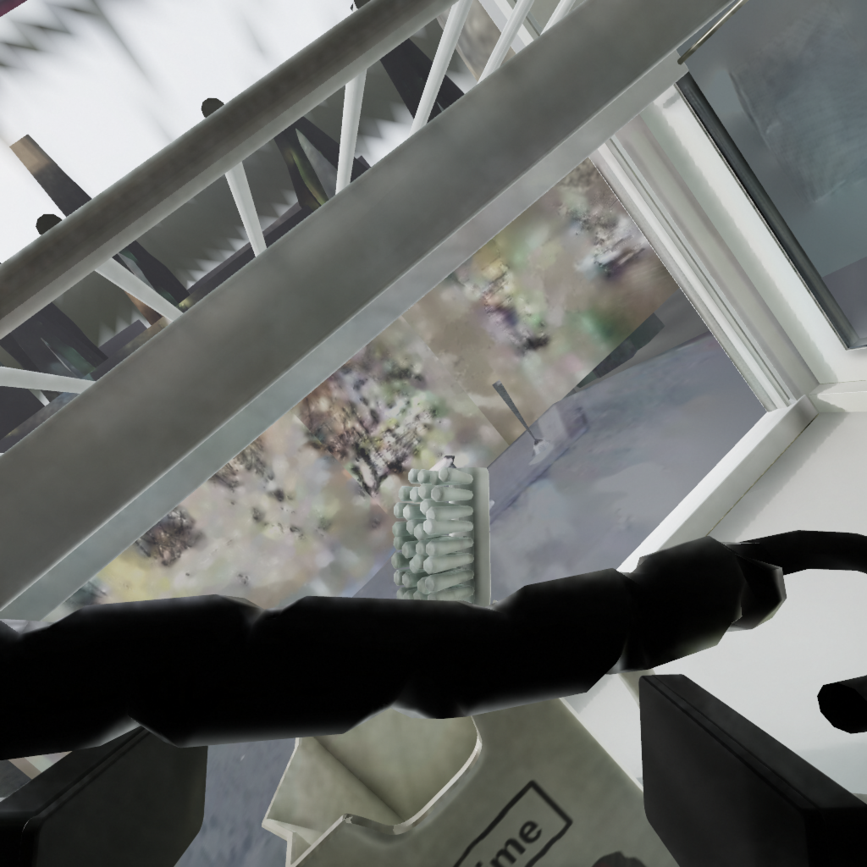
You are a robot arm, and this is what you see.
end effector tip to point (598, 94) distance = 15.5 cm
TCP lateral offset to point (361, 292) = Left: 1.8 cm
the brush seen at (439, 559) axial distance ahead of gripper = 9.6 cm
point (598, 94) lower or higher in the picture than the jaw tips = Higher
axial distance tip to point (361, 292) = 2.3 cm
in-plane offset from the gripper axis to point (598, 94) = Right: 4.4 cm, then up: 14.6 cm
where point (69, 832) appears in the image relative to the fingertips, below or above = Below
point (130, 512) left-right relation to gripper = Left
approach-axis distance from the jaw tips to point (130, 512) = 17.4 cm
